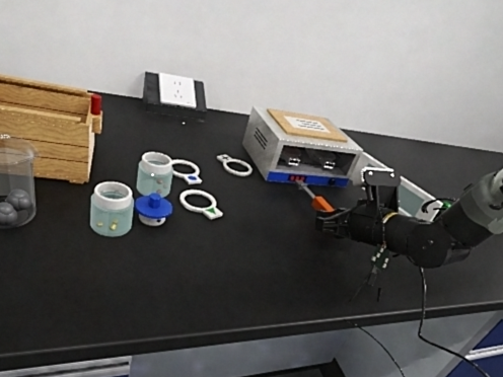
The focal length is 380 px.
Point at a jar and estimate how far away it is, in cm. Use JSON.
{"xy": [106, 221], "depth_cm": 50.7}
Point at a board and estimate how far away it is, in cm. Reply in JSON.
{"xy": [309, 129], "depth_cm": 80.2}
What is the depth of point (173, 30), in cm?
89.3
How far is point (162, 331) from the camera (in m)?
0.426
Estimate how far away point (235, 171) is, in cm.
77.1
